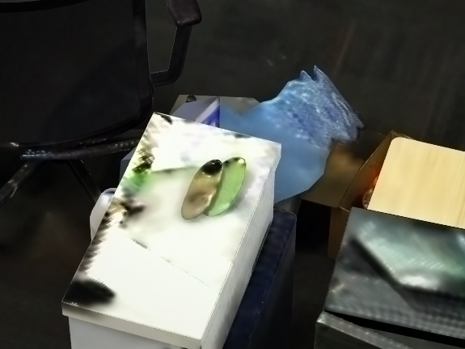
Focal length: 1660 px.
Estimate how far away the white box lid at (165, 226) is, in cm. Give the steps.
Physical size ≈ 29.7 cm
Edge pixels: (110, 203), (240, 257)
Size in the image = √((240 − 110)² + (257 − 203)²) = 141 px
Depth = focal length × physical size / size in the image = 1660 × 29.7 / 141 = 349.7 cm
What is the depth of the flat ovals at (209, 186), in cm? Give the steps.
Physical size ≈ 9.8 cm
Edge pixels: (193, 178), (235, 199)
Size in the image = √((235 − 193)² + (199 − 178)²) = 47 px
Depth = focal length × physical size / size in the image = 1660 × 9.8 / 47 = 346.1 cm
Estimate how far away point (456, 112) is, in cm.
504.6
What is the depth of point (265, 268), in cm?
359.3
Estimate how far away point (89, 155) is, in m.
4.381
